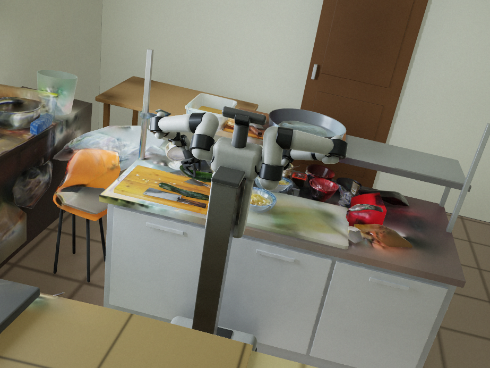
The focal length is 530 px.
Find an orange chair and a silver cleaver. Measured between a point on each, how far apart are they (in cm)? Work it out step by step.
Orange chair: at (77, 171), depth ≈ 328.0 cm
Silver cleaver: at (200, 205), depth ≈ 265.0 cm
Gap in the image plane ≈ 87.2 cm
Depth gap = 328.0 − 265.0 = 63.0 cm
Straight-line distance = √(gap in the image plane² + depth gap²) = √(87.2² + 63.0²) = 107.6 cm
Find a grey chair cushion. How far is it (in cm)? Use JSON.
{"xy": [80, 197], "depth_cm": 317.1}
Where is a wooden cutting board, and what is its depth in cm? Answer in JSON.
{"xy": [151, 178], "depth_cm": 284.8}
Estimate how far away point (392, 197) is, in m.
3.110
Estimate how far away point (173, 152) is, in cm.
297.4
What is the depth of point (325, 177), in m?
3.091
